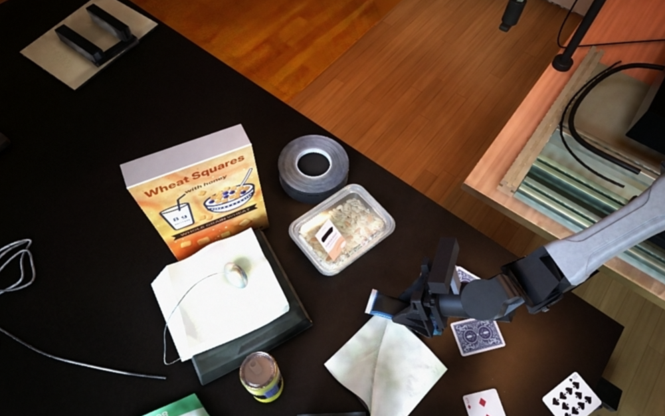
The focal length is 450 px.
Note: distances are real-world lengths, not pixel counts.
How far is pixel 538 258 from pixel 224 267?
513 mm

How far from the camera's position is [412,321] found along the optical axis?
0.76 metres

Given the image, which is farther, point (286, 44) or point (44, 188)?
point (286, 44)

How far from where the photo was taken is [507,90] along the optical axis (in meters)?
2.17

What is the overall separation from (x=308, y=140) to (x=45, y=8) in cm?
90.8

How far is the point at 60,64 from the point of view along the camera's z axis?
3.808 ft

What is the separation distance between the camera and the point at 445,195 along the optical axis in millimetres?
1871

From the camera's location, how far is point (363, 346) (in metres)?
0.83

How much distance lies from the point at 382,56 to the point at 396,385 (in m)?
1.83

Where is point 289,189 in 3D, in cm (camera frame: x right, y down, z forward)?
(-9.3, -3.9, 96.7)

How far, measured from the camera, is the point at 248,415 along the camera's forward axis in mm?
773

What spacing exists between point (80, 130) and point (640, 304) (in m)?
1.91

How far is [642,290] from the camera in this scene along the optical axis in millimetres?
937

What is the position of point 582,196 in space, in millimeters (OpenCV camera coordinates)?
(558, -26, 998)

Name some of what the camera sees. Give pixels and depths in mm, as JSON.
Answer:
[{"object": "orange box", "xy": [189, 193], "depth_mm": 735}, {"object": "grey cylinder", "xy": [301, 199], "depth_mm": 972}, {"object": "white rectangular sheet", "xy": [373, 369], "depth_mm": 804}]

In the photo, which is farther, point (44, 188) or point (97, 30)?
point (97, 30)

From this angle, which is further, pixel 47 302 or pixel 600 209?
pixel 600 209

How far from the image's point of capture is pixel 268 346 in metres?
0.81
